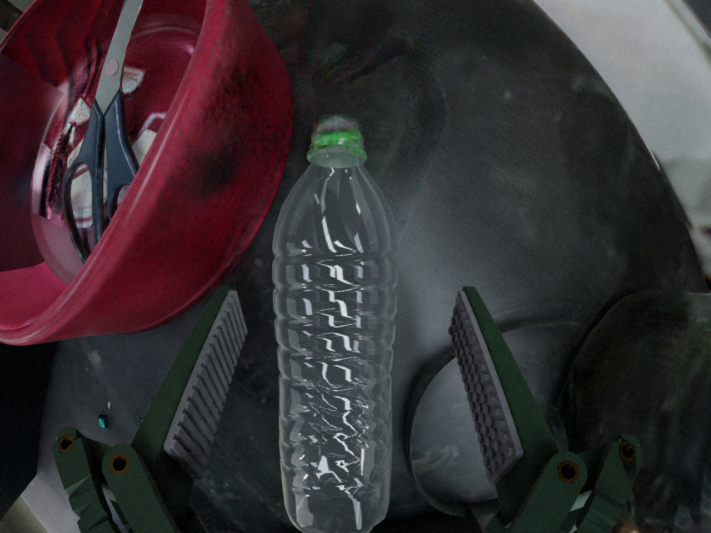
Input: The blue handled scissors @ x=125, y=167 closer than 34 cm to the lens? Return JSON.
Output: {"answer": true}
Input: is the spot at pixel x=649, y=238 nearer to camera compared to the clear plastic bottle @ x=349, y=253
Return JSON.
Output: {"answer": false}
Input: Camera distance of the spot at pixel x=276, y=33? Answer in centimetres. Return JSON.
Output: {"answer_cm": 19.7}
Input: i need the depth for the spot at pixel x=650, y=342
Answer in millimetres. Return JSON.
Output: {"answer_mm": 126}
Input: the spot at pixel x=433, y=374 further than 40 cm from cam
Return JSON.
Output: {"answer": false}
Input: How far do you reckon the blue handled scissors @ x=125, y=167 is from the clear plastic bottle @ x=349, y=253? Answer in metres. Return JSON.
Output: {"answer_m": 0.132}
